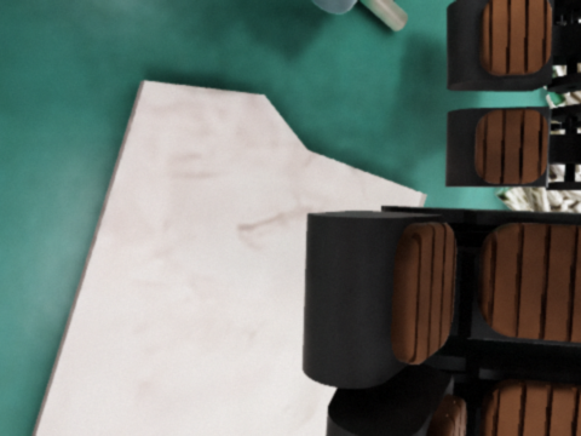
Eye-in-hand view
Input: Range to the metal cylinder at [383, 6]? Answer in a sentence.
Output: It's about 9.8 cm away.
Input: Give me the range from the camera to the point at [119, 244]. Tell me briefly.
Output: Maybe 8.4 cm.
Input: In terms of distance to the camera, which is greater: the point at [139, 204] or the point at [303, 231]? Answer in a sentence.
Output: The point at [303, 231] is further.
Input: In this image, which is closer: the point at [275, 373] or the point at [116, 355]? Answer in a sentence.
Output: The point at [116, 355] is nearer.
